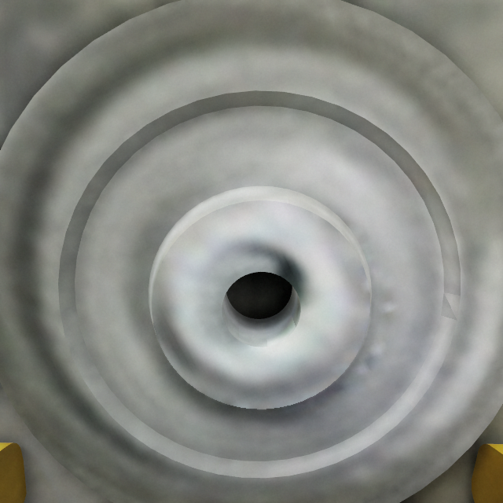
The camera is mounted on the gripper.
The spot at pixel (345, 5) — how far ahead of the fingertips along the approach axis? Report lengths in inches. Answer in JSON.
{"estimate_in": 0.2}

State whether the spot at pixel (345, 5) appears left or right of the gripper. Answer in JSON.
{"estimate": "right"}

